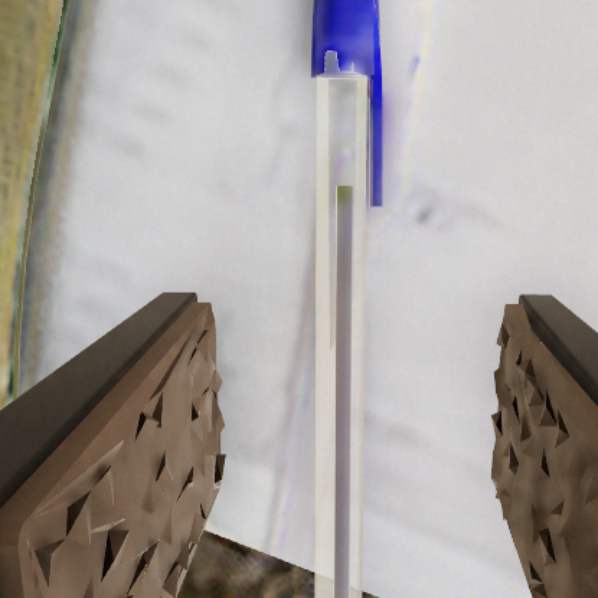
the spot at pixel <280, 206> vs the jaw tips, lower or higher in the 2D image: Higher
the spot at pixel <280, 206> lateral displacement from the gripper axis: Left: 0.5 inches
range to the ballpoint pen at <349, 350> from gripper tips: 0.9 inches
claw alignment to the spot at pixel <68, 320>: Left: 1.9 inches and up: 0.0 inches
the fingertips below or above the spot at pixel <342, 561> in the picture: Above
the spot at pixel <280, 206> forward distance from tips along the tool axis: 1.3 inches
